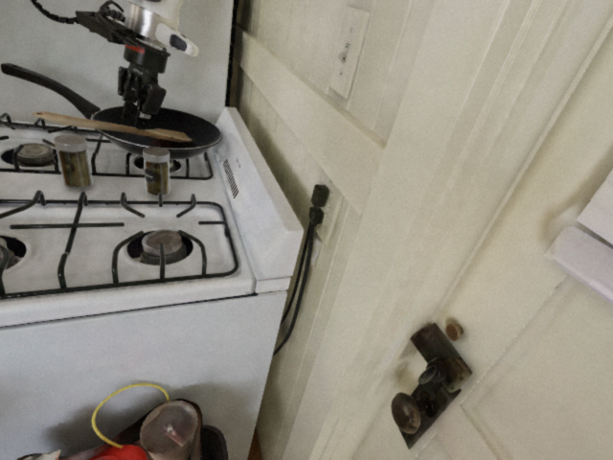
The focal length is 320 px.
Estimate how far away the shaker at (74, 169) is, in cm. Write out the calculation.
Actual span ≈ 7.2 cm
Edges: (72, 152), (78, 189)
Span in pixels = √((78 − 72)² + (189 − 152)²) = 37 px
Distance from the camera = focal length × actual span ÷ span in pixels = 320 × 7.2 ÷ 37 = 62.3 cm
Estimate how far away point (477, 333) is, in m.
0.45
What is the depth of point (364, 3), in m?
0.45
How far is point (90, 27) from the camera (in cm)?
58.2
